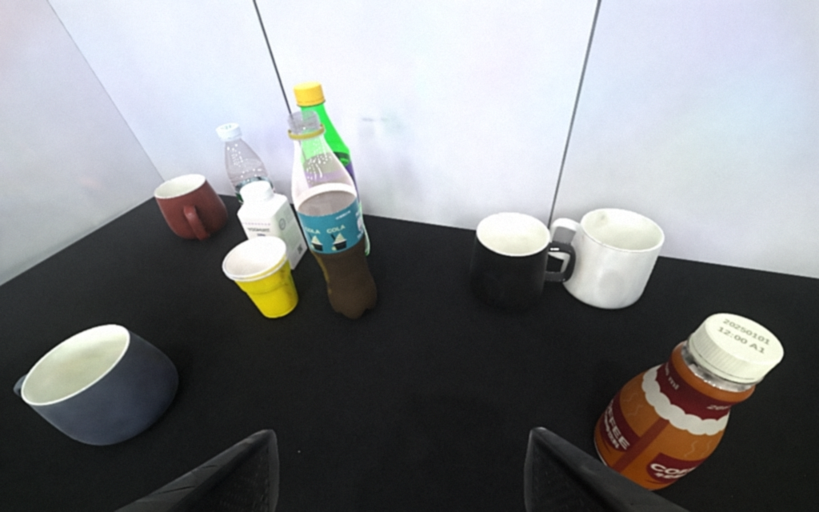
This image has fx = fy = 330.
Prompt: How far to the side of the end effector does the cup seen at (517,247) lie? Answer in a sentence.
Response: Centering the tool tip on the cup seen at (517,247) calls for a sideways translation of 5.8 inches to the right.

Prompt: Check the distance from my fingertips to the orange brown coffee bottle seen at (682,425). Answer in a sentence.
Response: The distance separating the orange brown coffee bottle seen at (682,425) from the fingertips is 8.3 inches.

Prompt: Is the yellow cup seen at (275,288) left or right of the robot hand? Answer in a sentence.
Response: Relative to the end effector, the yellow cup seen at (275,288) falls on the left.

Prompt: how far is the white cup seen at (602,261) away from the gripper tips
Answer in a sentence.
Response: From the fingertips, the distance to the white cup seen at (602,261) comes to 13.7 inches.

Prompt: How much should the claw move across and up or down to aim at the cola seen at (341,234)? Answer in a sentence.
Response: Lining the jaws up with the cola requires a translation of 2.6 inches to the left and 3.0 inches up.

Prompt: how far sideways is the blue gray cup seen at (81,377) from the tool tip
Answer in a sentence.
Response: The off-center distance of the blue gray cup seen at (81,377) from the gripper centerline is 13.2 inches to the left.

Prompt: How far ahead along the tool axis is the blue gray cup seen at (81,377) from the TCP? Answer in a sentence.
Response: Along where the gripper points, the separation between its tips and the blue gray cup seen at (81,377) is 9.6 inches.

Prompt: what's the forward distance to the yellow cup seen at (275,288) from the fingertips along the tool axis
Answer in a sentence.
Response: To be level with the yellow cup seen at (275,288), the gripper must still advance 12.0 inches.

